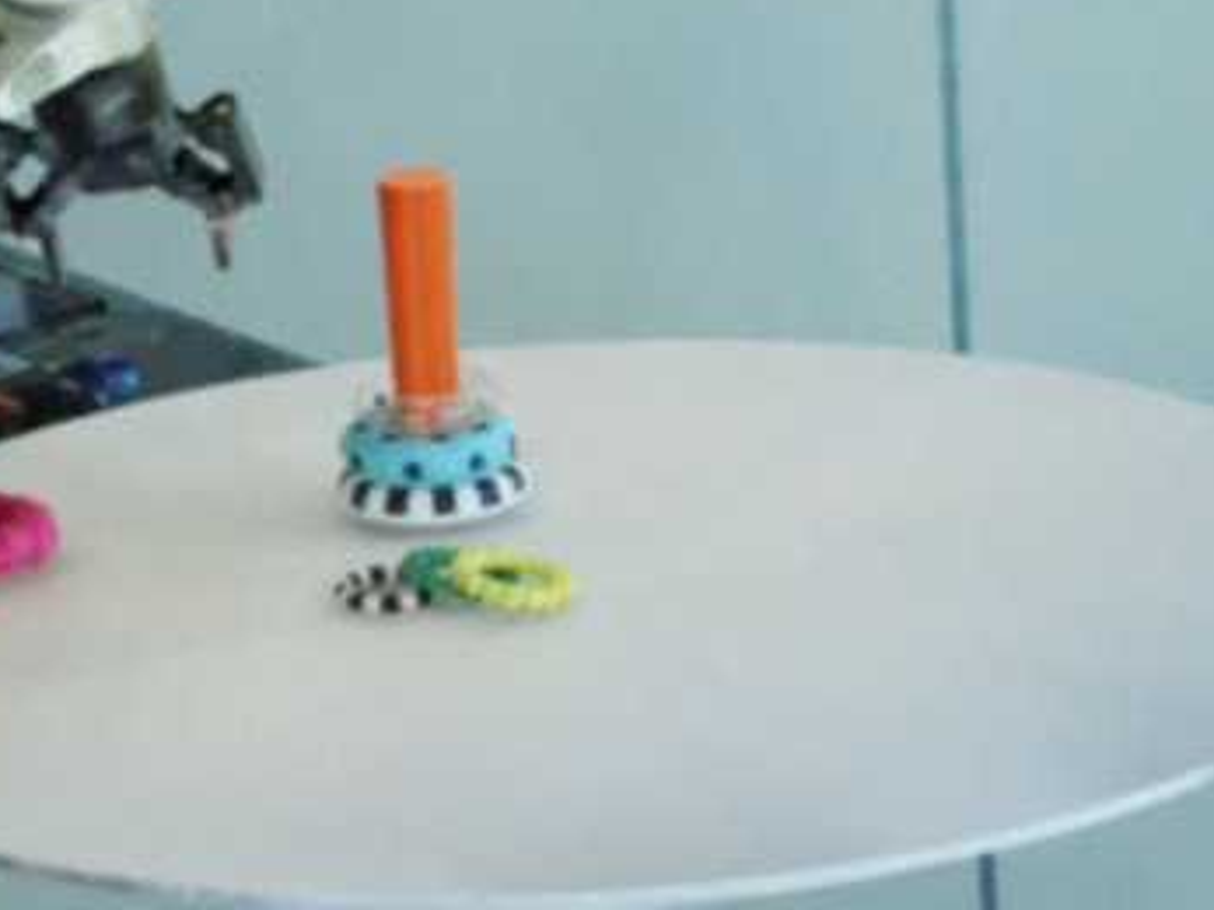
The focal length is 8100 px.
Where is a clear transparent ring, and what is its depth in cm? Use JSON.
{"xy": [372, 390], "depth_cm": 450.4}
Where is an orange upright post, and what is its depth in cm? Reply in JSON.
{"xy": [414, 330], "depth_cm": 448.7}
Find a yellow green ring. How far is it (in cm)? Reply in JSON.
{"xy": [558, 586], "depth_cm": 434.8}
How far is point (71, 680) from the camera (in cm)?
429.3
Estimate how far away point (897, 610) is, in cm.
431.1
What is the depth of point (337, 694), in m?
4.24
